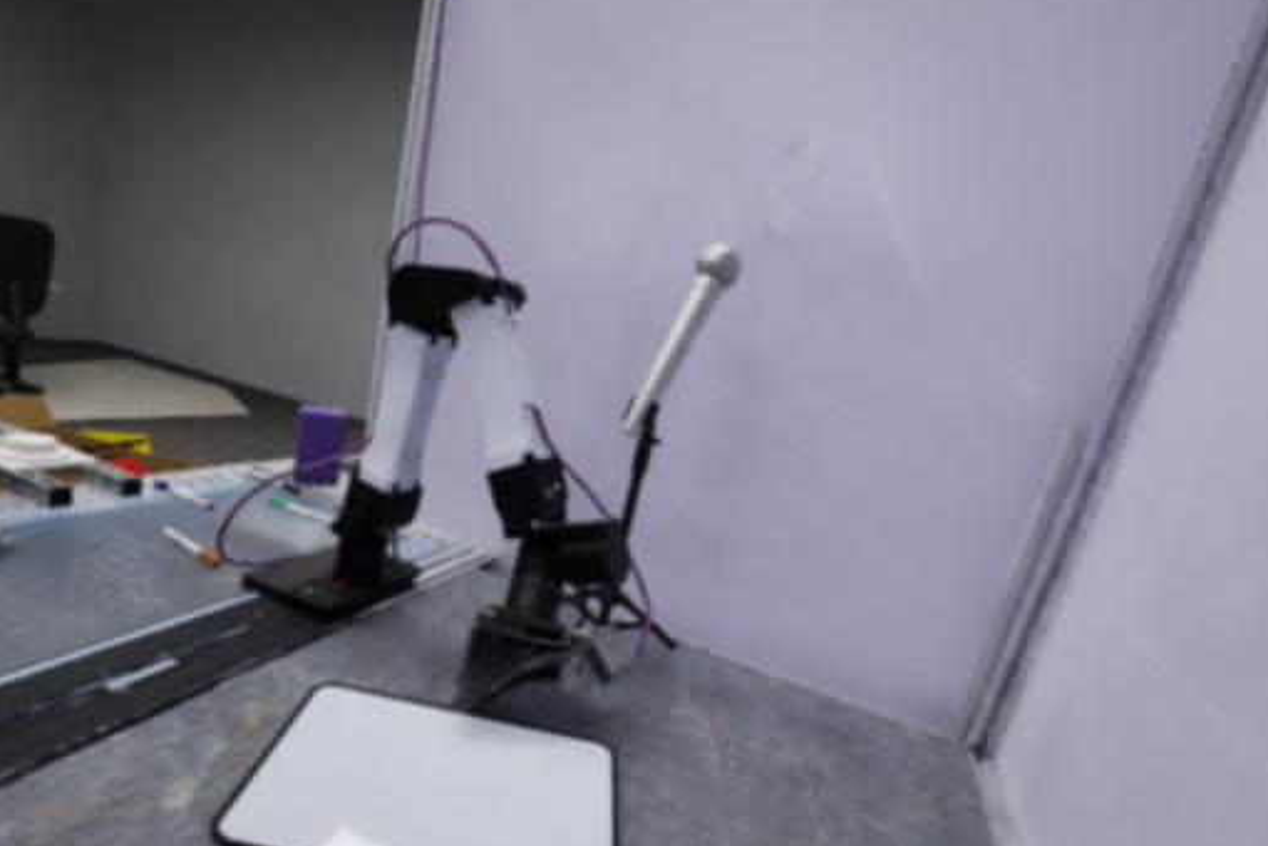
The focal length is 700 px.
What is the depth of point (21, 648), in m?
0.662
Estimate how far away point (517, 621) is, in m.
0.690
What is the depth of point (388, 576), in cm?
93.1
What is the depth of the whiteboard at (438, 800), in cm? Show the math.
Real size ≈ 30.0 cm
Edge pixels: (258, 760), (617, 840)
Apparent size = sqrt((617 - 258)^2 + (840 - 760)^2) = 368 px
Distance = focal length * real size / apparent size = 700 * 30.0 / 368 = 57.1 cm
